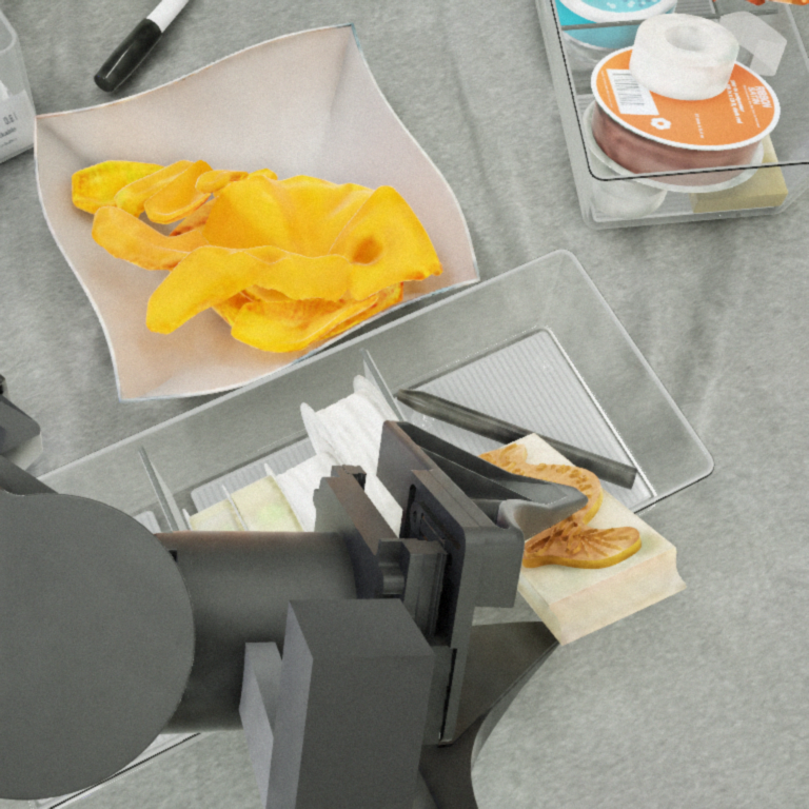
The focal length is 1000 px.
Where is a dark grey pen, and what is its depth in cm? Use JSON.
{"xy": [603, 468], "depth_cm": 47.4}
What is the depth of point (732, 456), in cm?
49.4
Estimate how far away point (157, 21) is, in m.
0.594
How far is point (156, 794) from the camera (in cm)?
42.7
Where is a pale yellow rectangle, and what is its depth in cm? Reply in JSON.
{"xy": [258, 505], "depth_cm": 40.0}
